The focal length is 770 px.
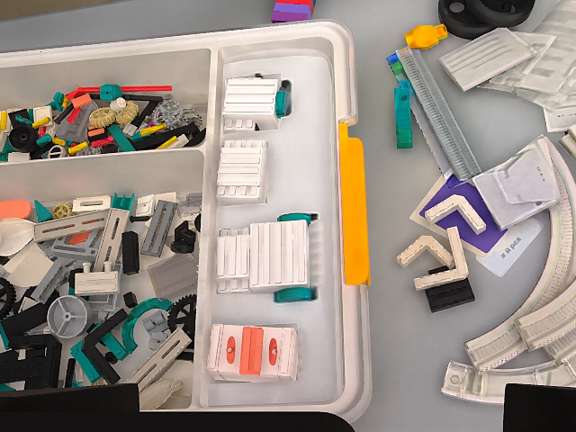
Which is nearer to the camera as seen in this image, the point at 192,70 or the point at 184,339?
the point at 184,339

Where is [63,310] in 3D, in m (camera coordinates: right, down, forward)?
(-0.170, 0.072, 0.587)

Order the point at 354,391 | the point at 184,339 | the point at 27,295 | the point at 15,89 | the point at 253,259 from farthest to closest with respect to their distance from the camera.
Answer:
the point at 15,89
the point at 27,295
the point at 184,339
the point at 253,259
the point at 354,391

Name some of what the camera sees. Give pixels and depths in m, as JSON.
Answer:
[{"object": "grey slotted bar", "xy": [148, 251], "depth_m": 0.604}, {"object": "grey straight rails", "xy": [412, 65], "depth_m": 0.654}, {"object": "white angle brick", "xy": [410, 253], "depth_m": 0.579}, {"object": "white ribbed block", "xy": [238, 272], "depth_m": 0.532}]

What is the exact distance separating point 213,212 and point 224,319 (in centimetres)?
7.9

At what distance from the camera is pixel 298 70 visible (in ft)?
1.98

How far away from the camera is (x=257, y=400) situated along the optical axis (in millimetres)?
500

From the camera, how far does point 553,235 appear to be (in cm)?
57.3

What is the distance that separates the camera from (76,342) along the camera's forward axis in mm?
598

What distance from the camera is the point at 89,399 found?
5.91 inches

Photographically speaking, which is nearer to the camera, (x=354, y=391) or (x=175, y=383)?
(x=354, y=391)

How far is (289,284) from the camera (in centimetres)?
52.2

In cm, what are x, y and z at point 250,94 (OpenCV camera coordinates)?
(-2.8, -9.2, 58.9)

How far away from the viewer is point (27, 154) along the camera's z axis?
25.65 inches

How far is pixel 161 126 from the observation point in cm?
63.6

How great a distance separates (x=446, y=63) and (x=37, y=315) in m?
0.39

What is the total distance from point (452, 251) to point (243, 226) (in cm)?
15.6

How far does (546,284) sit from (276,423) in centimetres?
48.8
